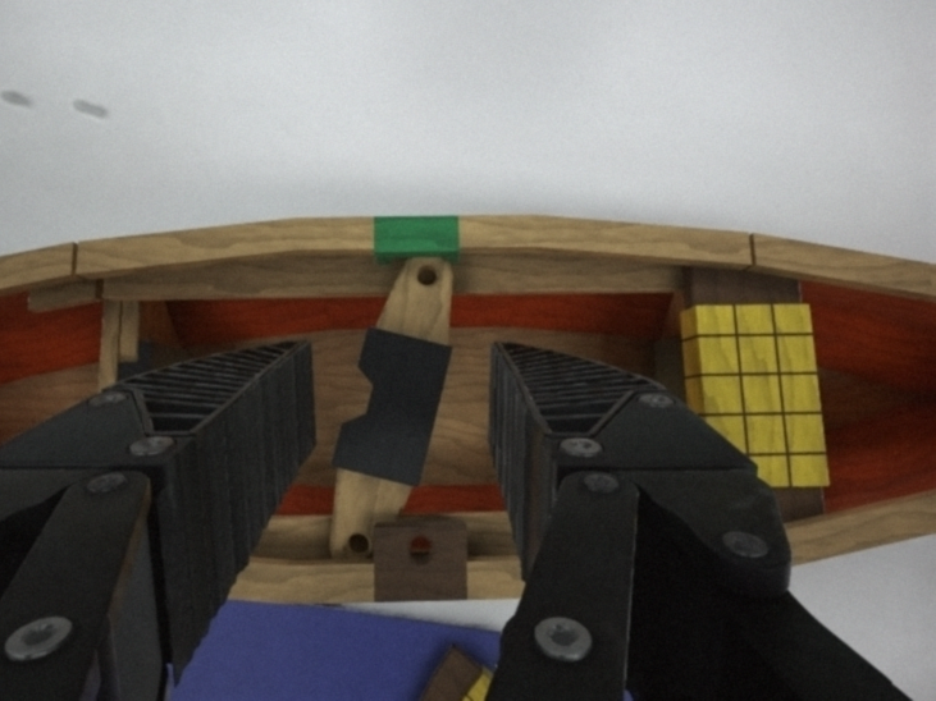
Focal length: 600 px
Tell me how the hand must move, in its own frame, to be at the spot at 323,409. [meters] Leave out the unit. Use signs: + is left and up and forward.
(+0.030, -0.021, +0.050)
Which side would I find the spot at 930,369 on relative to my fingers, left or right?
right
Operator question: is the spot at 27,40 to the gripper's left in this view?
Yes.
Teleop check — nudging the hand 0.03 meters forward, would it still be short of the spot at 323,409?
Yes.
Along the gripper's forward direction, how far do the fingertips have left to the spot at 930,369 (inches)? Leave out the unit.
2.0
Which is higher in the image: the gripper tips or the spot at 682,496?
The gripper tips.
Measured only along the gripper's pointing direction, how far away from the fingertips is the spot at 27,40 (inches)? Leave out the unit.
7.0
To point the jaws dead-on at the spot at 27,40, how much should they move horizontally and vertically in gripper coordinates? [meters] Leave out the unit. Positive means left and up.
(+0.194, +0.125)
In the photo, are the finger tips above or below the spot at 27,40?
Below.
